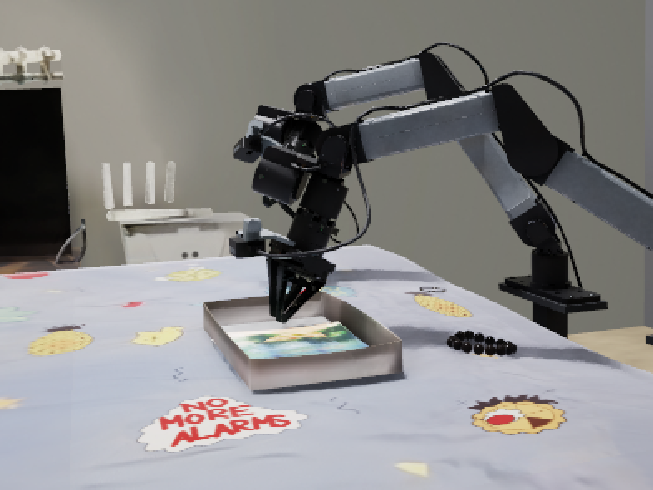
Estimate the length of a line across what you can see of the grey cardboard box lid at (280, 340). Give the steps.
Real size ≈ 21.8 cm
Edge pixels: (217, 347), (388, 330)
Apparent size = sqrt((388 - 217)^2 + (347 - 330)^2) = 172 px
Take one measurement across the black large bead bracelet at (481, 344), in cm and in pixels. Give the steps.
Real size ≈ 8.7 cm
Edge pixels: (447, 339), (516, 349)
Apparent size = sqrt((516 - 447)^2 + (349 - 339)^2) = 70 px
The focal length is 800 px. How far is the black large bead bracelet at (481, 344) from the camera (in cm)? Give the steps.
Distance = focal length * real size / apparent size = 800 * 8.7 / 70 = 99.4 cm
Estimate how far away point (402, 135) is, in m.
1.061
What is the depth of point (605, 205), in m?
1.007
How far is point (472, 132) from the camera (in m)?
1.038
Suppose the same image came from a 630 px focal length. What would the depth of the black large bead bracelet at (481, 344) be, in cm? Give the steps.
Distance = focal length * real size / apparent size = 630 * 8.7 / 70 = 78.3 cm
